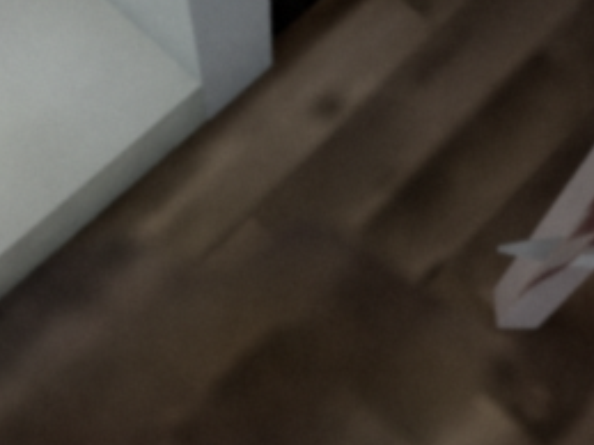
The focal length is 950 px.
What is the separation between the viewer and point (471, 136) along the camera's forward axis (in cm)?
111.0

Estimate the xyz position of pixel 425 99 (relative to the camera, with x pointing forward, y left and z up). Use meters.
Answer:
(1.126, -0.153, 0.147)

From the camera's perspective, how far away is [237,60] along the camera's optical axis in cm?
105.8

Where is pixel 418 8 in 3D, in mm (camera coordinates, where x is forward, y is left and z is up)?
(1171, -153, 269)

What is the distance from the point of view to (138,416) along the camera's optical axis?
100.0 centimetres

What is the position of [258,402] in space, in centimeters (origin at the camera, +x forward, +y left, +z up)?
(100.5, 4.0, -18.2)

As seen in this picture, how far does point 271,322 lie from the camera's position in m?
1.034

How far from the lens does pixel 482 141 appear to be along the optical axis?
1.108 m

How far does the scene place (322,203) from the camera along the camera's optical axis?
42.54 inches

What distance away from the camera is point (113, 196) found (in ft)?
3.516

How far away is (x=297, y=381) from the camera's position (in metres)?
1.012

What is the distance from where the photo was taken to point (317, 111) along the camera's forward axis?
3.676ft
